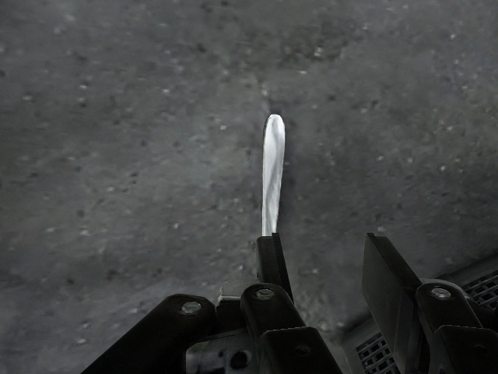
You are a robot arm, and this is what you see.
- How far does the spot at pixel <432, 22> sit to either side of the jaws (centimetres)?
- Right by 7.8cm
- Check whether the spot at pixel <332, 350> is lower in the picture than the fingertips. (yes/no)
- Yes
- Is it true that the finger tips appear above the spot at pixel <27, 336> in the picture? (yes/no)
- Yes
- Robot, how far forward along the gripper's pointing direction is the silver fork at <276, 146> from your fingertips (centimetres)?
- 11.6cm
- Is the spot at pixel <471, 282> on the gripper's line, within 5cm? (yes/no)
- No
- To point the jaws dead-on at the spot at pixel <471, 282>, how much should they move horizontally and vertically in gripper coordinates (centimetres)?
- Right by 11.0cm, then down by 6.5cm
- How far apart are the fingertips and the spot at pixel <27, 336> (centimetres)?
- 22.0cm
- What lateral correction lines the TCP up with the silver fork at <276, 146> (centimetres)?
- Left by 0.5cm
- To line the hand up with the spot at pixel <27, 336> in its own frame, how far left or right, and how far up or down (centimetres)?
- Left by 15.7cm, then down by 10.4cm
